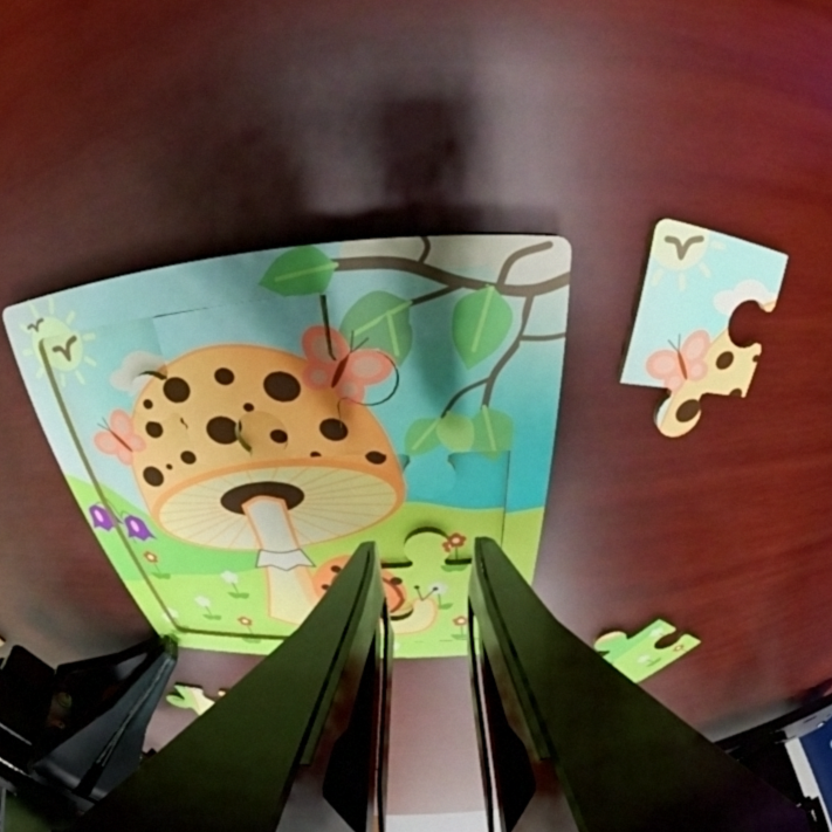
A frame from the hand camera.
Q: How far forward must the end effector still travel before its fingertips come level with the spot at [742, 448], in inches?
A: 1.2 inches
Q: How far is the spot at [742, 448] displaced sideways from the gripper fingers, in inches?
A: right by 3.9 inches
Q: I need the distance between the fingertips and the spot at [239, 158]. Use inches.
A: 3.7 inches
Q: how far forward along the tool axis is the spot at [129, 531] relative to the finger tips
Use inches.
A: 1.2 inches
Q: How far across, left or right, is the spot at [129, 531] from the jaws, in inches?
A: left by 3.8 inches
